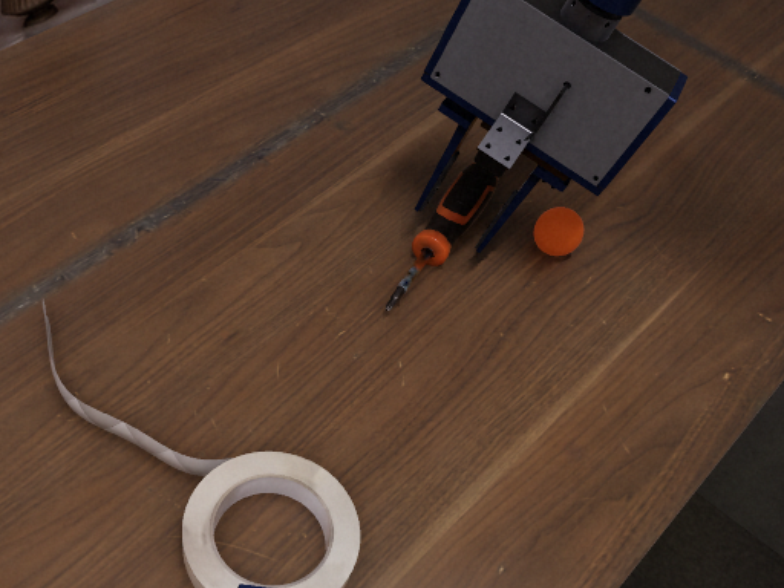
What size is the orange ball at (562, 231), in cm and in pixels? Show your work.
Physical size ~ 4.0 cm
Opposite edges: (534, 231), (583, 231)
Apparent size = 583 - 534 = 49 px
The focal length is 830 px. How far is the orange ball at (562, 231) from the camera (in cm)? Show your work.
Depth = focal length * physical size / apparent size = 830 * 4.0 / 49 = 67.8 cm
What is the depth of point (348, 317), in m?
0.672
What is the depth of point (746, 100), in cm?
88.4
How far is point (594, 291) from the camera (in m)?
0.713
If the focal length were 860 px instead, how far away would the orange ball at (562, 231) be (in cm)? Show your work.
Depth = focal length * physical size / apparent size = 860 * 4.0 / 49 = 70.2 cm
